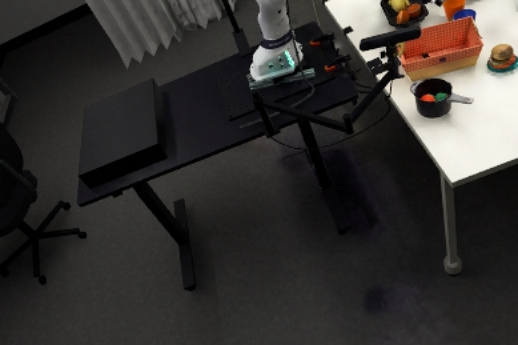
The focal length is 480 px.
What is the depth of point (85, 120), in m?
2.171
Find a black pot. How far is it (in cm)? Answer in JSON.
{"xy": [429, 85], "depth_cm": 163.6}
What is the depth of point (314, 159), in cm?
233.8
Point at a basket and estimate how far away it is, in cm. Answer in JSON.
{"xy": [457, 55], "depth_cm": 164.8}
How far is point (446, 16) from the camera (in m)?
1.861
